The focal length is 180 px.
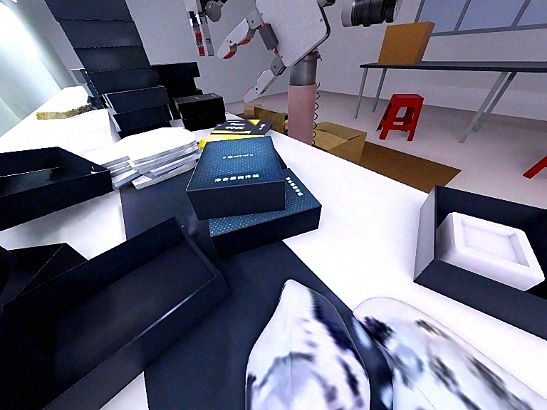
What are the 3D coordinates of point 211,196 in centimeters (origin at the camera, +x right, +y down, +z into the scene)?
(-8.2, -1.1, 24.2)

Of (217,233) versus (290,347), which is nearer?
(290,347)

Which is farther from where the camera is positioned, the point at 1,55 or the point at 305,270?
the point at 1,55

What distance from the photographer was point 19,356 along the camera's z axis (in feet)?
0.56

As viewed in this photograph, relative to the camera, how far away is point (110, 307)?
0.748 feet

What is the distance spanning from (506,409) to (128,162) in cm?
65.2

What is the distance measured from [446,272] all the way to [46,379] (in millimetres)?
425

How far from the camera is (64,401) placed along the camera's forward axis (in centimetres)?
13.5

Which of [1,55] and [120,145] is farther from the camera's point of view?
[1,55]

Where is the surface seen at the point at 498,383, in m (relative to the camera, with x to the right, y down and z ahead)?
(0.188, 0.149, 0.153)

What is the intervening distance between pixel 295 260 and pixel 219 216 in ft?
0.43

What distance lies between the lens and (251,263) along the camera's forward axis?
0.27 metres

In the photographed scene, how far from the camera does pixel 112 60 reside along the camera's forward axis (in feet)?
1.75

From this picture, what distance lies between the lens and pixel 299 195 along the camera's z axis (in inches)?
11.83

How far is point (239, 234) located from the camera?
0.845ft

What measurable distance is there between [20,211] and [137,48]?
55.5 centimetres

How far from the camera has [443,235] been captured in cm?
26.5
